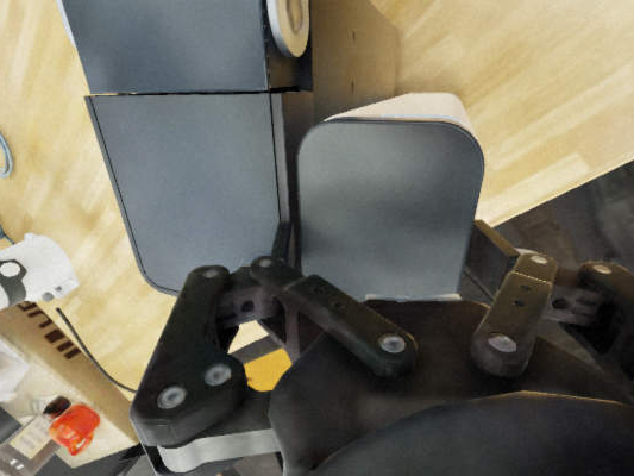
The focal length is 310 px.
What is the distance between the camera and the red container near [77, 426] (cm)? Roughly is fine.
About 98cm from the camera.
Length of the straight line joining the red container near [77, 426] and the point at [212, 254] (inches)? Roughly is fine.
About 47in apart.
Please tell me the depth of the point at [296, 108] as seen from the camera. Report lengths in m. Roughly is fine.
About 0.15m from the camera.
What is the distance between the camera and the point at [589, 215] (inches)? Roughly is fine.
Approximately 39in.
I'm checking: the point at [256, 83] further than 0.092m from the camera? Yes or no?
Yes.
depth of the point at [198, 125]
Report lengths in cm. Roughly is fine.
About 15cm.
